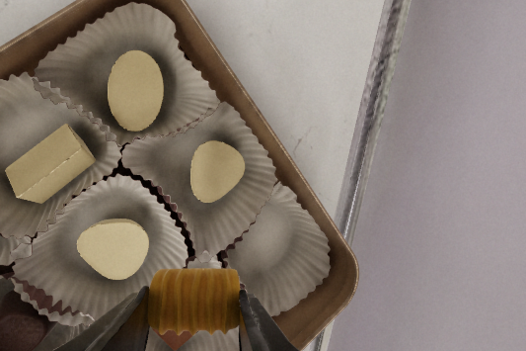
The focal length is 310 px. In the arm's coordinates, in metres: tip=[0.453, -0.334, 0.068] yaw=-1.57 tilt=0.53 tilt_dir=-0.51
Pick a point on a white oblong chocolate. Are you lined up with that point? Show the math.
White oblong chocolate: pixel (50, 164)
Spot straight below the gripper: (170, 222)
Gap right in the image ~ -0.055 m
Gap up in the image ~ 0.033 m
Image right, in the arm's axes = (cos(yaw), sin(yaw)) = (cos(-1.57), sin(-1.57)) = (0.001, -1.000)
Image up, in the arm's axes = (-sin(yaw), cos(yaw)) = (1.000, 0.001)
Move = gap right * image right + gap up * image up = -0.055 * (0.001, -1.000) + 0.033 * (1.000, 0.001) = (0.033, 0.055) m
Target = tip + move = (0.453, -0.334) + (0.033, 0.055) = (0.486, -0.279) m
Length of the move = sqrt(0.033**2 + 0.055**2) = 0.064 m
Lined up (within 0.02 m)? 0.064 >= 0.02, so no
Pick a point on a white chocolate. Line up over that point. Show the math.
White chocolate: pixel (141, 76)
Spot straight below the gripper: (170, 222)
Gap right in the image ~ -0.012 m
Gap up in the image ~ 0.076 m
Image right, in the arm's axes = (cos(yaw), sin(yaw)) = (cos(-1.57), sin(-1.57)) = (0.001, -1.000)
Image up, in the arm's axes = (-sin(yaw), cos(yaw)) = (1.000, 0.001)
Move = gap right * image right + gap up * image up = -0.012 * (0.001, -1.000) + 0.076 * (1.000, 0.001) = (0.076, 0.012) m
Target = tip + move = (0.453, -0.334) + (0.076, 0.012) = (0.529, -0.322) m
Length of the move = sqrt(0.076**2 + 0.012**2) = 0.077 m
Lined up to begin with (within 0.02 m)? 0.077 >= 0.02, so no
